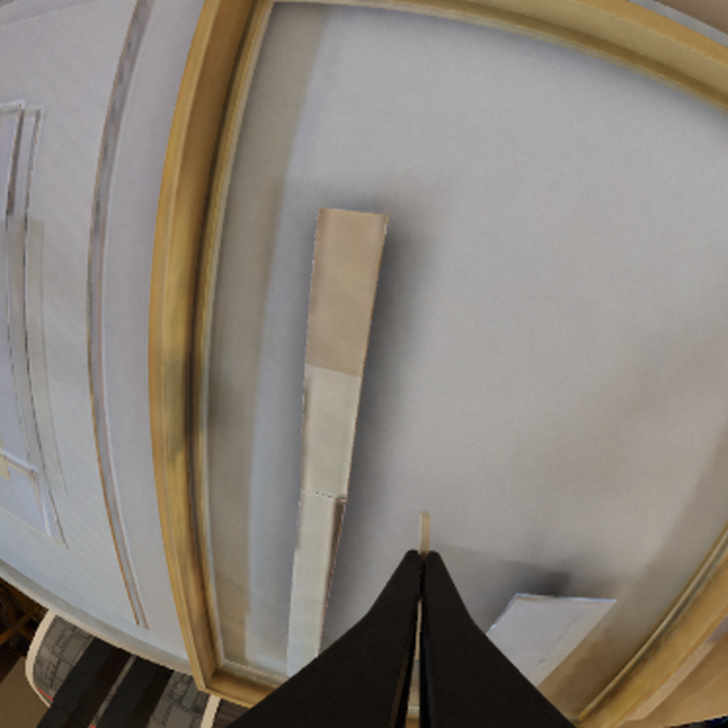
the off-white strip located at (x=324, y=369) along-axis offset from the jaw tips - 2.3 cm
offset from gripper axis to the off-white strip located at (x=324, y=369) - 2.5 cm left, 4.3 cm up
